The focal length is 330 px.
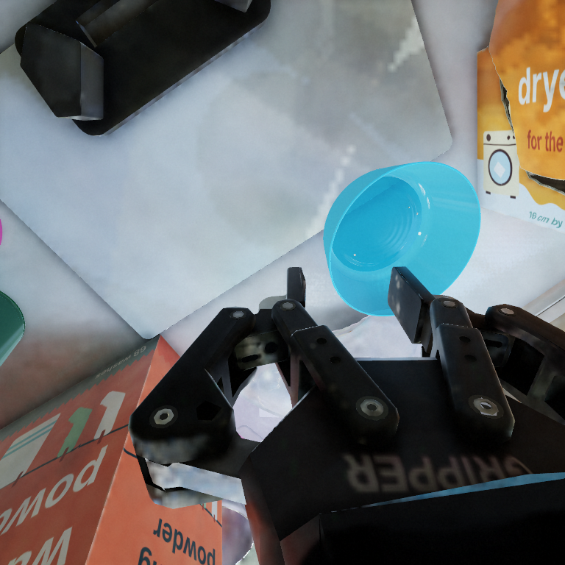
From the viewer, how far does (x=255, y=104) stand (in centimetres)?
22.2

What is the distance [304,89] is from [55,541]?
286 millimetres

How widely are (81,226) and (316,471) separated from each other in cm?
23.9

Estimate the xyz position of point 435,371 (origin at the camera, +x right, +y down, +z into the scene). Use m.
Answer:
(0.044, 0.026, 0.094)

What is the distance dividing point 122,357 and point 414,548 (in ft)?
0.96

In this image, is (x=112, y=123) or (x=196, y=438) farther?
(x=112, y=123)

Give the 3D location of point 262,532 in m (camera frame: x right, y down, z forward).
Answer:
(-0.004, 0.049, 0.063)

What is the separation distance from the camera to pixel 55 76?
0.16 m

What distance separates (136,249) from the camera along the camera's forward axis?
24.7 cm

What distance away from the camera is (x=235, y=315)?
0.12 m

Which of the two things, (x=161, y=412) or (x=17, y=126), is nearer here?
(x=161, y=412)

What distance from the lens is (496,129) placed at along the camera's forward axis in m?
0.24

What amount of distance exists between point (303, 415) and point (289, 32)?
0.23 metres

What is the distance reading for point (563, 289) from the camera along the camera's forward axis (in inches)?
13.38

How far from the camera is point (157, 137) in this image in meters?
0.22

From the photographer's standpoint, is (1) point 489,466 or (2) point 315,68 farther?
(2) point 315,68

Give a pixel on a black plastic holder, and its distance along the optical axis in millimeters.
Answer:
(128, 68), 190 millimeters

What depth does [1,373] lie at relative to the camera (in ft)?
0.90

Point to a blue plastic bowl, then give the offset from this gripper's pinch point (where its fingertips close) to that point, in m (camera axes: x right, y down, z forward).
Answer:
(382,210), offset (0.050, -0.060, 0.097)
